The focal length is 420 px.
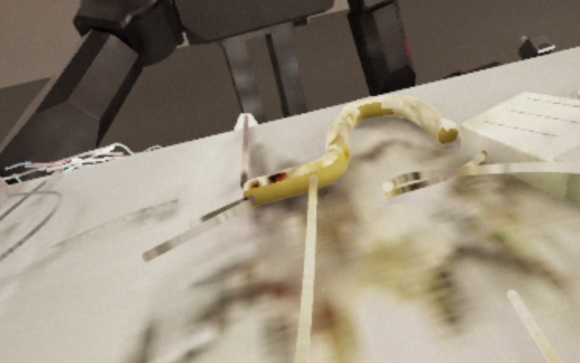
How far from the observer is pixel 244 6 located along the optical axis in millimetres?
655

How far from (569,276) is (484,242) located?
2.2 cm

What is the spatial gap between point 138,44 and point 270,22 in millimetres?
207

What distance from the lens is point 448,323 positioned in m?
0.097

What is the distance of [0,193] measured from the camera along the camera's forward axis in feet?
0.648

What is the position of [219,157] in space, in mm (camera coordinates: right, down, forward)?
(-30, -12, 190)

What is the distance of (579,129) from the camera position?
0.414 ft

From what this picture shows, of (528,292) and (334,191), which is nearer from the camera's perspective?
(528,292)

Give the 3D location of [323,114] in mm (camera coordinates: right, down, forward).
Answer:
(18, -34, 204)

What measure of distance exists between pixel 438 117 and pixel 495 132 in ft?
0.085

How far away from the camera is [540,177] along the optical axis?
122 mm

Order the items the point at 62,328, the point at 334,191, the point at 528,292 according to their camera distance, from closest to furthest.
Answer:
the point at 528,292, the point at 62,328, the point at 334,191

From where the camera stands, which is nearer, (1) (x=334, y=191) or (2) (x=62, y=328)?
(2) (x=62, y=328)

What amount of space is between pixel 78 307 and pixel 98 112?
0.496 metres

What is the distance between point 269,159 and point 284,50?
0.708 meters

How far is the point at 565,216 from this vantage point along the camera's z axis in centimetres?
11.5

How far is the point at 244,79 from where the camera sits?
846 mm

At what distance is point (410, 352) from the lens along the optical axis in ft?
0.308

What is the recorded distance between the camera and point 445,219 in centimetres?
12.5

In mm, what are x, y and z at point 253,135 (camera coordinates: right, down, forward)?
(-16, -23, 201)

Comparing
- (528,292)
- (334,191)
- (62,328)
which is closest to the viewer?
(528,292)
